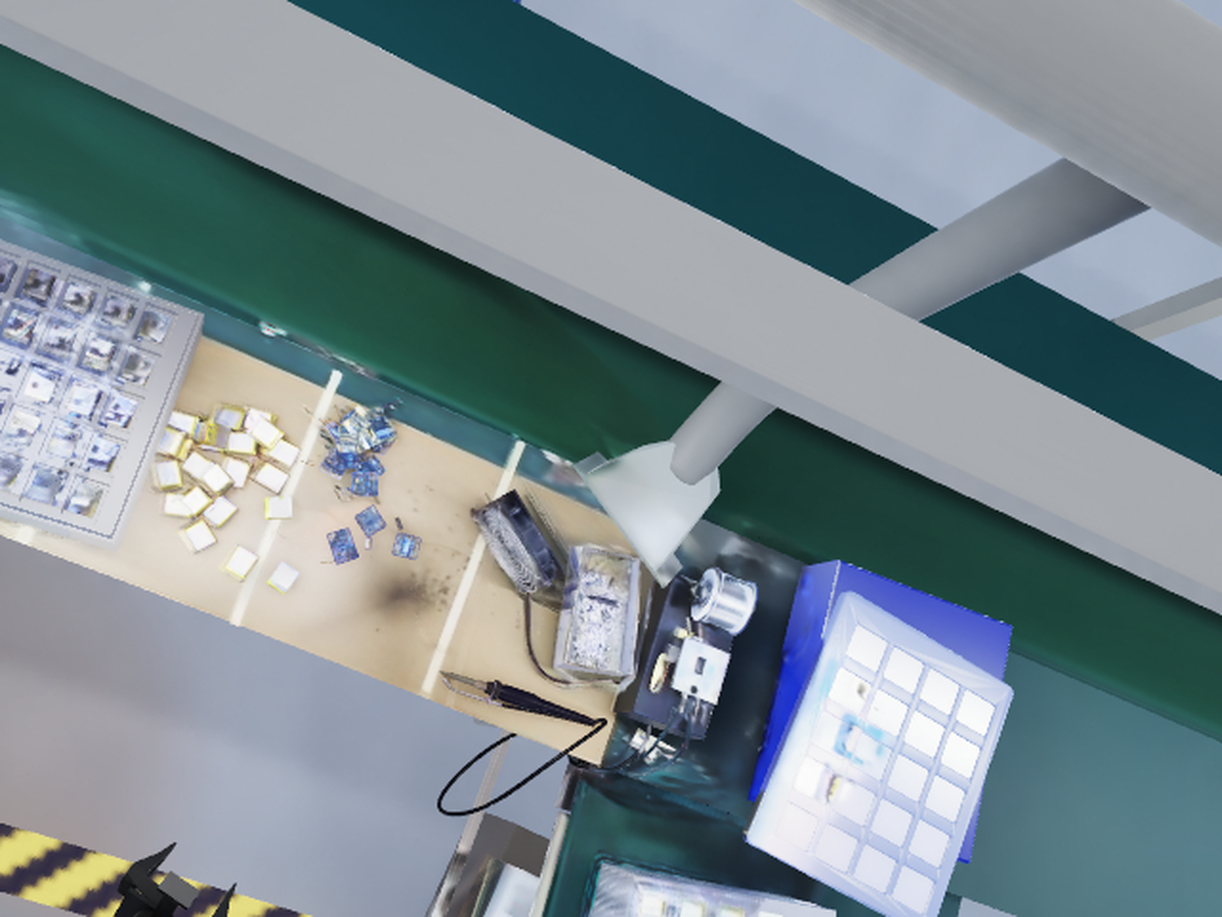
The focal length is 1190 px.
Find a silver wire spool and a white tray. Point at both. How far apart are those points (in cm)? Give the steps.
Silver wire spool: at (722, 612), depth ≈ 147.4 cm
White tray: at (862, 711), depth ≈ 154.4 cm
Gap across the image ≈ 23.3 cm
Depth gap = 154.4 - 147.4 = 7.0 cm
Total distance = √(gap across the image² + depth gap²) = √(23.3² + 7.0²) = 24.3 cm
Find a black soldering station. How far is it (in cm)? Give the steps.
Location: (669, 625)
Opposite edges: (657, 727), (701, 586)
Apparent size = √((701 - 657)² + (727 - 586)²) = 148 px
Actual size ≈ 18.9 cm
Depth = focal length · actual size / apparent size = 1190 · 18.9 / 148 = 152.0 cm
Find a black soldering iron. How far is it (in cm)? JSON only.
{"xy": [524, 703], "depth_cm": 149.1}
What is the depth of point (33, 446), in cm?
127.0
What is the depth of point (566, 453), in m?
1.596
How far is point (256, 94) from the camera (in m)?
0.542
